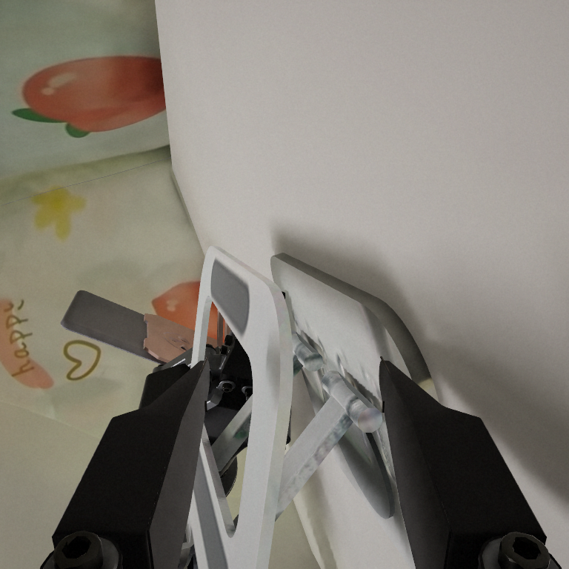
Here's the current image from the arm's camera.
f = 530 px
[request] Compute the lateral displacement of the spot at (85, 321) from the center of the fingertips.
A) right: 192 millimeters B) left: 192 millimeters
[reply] B) left: 192 millimeters
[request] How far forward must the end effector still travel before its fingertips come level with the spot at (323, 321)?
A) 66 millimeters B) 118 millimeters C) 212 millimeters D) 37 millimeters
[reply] A) 66 millimeters
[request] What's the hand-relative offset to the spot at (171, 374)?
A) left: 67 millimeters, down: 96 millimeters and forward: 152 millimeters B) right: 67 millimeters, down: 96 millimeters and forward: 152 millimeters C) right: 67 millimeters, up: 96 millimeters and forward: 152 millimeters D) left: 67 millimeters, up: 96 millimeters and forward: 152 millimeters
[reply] A) left: 67 millimeters, down: 96 millimeters and forward: 152 millimeters
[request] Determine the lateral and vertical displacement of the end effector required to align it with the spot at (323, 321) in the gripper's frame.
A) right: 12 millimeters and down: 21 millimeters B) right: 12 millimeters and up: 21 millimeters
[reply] A) right: 12 millimeters and down: 21 millimeters
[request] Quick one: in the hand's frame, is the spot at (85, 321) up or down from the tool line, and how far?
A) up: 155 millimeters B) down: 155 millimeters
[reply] B) down: 155 millimeters
